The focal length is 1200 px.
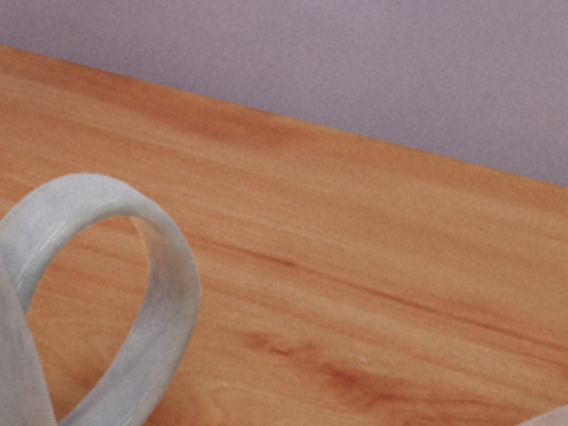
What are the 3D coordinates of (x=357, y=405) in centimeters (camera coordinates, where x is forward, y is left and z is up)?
(29.7, -1.8, -4.7)

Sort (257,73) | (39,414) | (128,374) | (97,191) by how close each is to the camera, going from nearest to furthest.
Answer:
(39,414) → (97,191) → (128,374) → (257,73)

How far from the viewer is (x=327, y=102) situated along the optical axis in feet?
1.417

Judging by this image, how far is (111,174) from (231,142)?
0.047m

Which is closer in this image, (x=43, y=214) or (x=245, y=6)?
(x=43, y=214)

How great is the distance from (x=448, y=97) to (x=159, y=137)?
0.334 feet

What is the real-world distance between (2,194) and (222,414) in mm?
131

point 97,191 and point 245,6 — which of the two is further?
point 245,6

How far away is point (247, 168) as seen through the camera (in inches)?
15.97

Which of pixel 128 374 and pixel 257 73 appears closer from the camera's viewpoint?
pixel 128 374

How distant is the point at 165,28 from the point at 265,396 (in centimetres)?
19.5

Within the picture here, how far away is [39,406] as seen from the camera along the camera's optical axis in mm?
193

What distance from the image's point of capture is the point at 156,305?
244 millimetres

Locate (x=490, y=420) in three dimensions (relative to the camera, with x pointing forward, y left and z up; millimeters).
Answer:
(293, -50, -51)

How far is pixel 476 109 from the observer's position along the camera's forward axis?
405 millimetres

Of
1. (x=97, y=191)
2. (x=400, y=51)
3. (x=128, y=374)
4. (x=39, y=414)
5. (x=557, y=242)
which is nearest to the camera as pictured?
(x=39, y=414)

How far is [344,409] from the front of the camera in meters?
0.295

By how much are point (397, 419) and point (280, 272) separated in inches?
2.79

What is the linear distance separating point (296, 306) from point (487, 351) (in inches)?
2.11

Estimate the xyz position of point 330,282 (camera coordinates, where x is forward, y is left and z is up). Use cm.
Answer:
(34.5, -1.3, -2.0)

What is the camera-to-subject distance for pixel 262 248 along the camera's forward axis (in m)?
0.360

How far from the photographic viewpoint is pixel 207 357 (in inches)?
12.27

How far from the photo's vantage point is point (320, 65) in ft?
1.399
